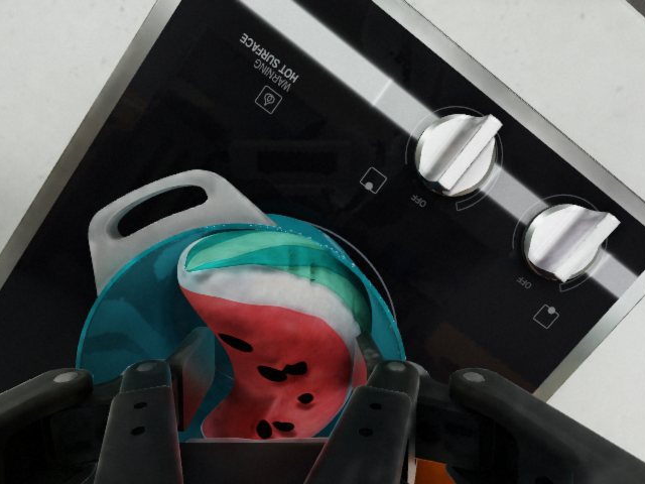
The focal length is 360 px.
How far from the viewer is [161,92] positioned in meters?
0.182

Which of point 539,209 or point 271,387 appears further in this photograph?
point 539,209

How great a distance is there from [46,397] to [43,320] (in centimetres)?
15.1

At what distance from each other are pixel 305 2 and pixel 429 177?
10.6cm

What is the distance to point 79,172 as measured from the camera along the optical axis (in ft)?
0.611

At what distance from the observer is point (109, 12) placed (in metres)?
0.179

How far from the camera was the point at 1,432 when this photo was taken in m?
0.070

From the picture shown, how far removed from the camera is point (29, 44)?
18.0 centimetres

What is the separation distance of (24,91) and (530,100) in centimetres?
26.6

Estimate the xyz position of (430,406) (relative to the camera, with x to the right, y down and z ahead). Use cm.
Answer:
(2.7, 4.1, 9.2)

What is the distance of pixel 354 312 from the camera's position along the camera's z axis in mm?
129

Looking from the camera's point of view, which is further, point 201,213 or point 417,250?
point 417,250

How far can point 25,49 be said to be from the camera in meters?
0.180

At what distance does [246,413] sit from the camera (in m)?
0.141

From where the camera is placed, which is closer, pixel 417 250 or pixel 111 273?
pixel 111 273

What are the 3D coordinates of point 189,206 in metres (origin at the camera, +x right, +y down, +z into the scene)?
(-0.071, -0.019, 0.192)

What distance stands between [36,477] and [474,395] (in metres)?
0.107

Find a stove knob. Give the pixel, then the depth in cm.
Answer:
[555, 249], 19.5 cm
